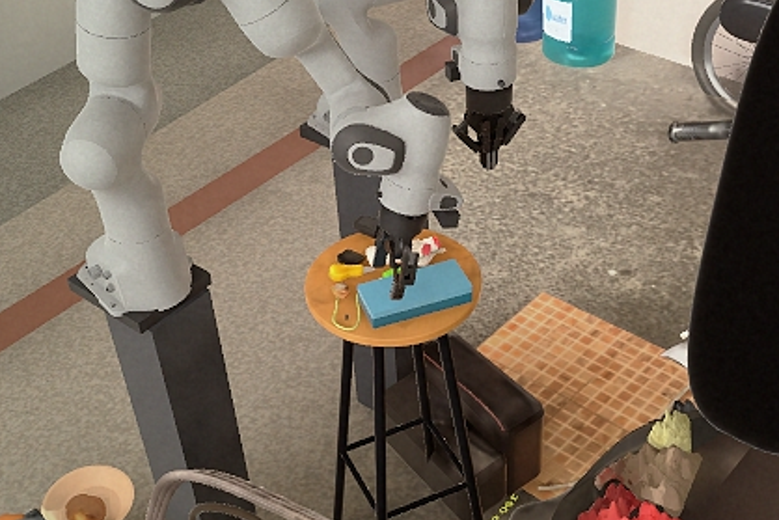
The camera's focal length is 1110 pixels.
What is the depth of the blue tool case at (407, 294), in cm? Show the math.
Actual size ≈ 18.6 cm
Opposite edges: (361, 307), (467, 279)
Apparent size = √((467 - 361)² + (307 - 279)²) = 110 px
Distance from the camera = focal length × actual size / apparent size = 1110 × 18.6 / 110 = 187.7 cm
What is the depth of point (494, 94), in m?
1.750
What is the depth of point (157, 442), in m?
2.181
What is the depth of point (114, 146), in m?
1.669
